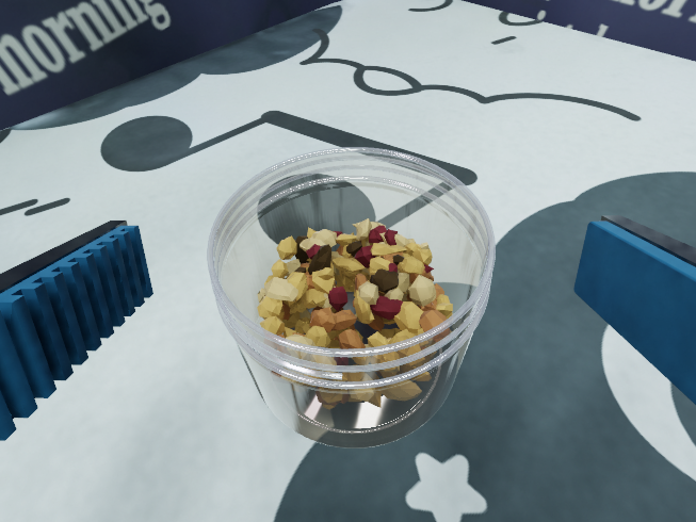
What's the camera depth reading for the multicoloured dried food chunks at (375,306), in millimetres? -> 133
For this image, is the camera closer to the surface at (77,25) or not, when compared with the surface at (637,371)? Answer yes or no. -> no
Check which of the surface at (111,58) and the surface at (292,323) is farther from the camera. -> surface at (111,58)
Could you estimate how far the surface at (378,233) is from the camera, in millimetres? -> 149
